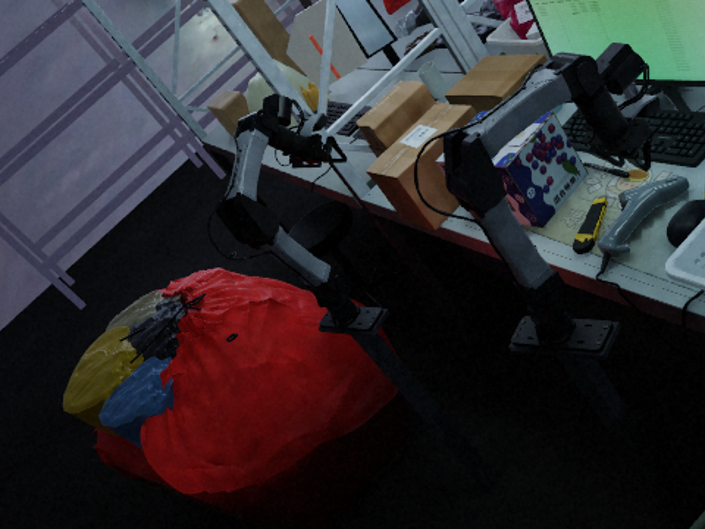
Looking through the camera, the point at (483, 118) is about 1.28 meters away.
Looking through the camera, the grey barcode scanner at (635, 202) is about 1.58 meters away.
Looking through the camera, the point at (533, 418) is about 2.39 meters away.
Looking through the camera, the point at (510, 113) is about 1.27 meters away.
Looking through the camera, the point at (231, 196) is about 1.72 meters away.
